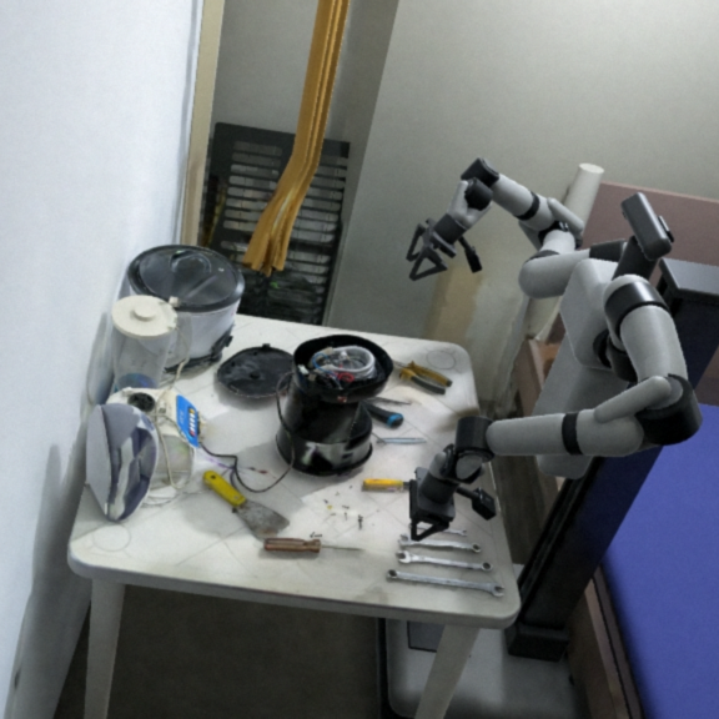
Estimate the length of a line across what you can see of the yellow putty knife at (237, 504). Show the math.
Real span ≈ 18.2 cm
Endpoints: (203, 482), (279, 532)
Span in the image = sqrt((279 - 203)^2 + (532 - 482)^2) = 91 px
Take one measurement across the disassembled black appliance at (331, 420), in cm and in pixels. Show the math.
Real span ≈ 28.7 cm
Endpoints: (322, 476), (347, 334)
Span in the image = sqrt((347 - 322)^2 + (476 - 334)^2) = 144 px
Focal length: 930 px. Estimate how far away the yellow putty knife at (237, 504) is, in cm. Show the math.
Depth = focal length * real span / span in the image = 930 * 18.2 / 91 = 186.0 cm
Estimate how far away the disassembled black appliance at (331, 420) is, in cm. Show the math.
Depth = focal length * real span / span in the image = 930 * 28.7 / 144 = 185.4 cm
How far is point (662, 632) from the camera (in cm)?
201.2
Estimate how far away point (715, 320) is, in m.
1.65
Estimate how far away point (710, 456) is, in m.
2.53
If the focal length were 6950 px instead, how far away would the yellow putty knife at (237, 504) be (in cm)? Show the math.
Depth = focal length * real span / span in the image = 6950 * 18.2 / 91 = 1390.0 cm
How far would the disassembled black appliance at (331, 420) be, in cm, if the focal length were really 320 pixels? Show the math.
Depth = focal length * real span / span in the image = 320 * 28.7 / 144 = 63.8 cm
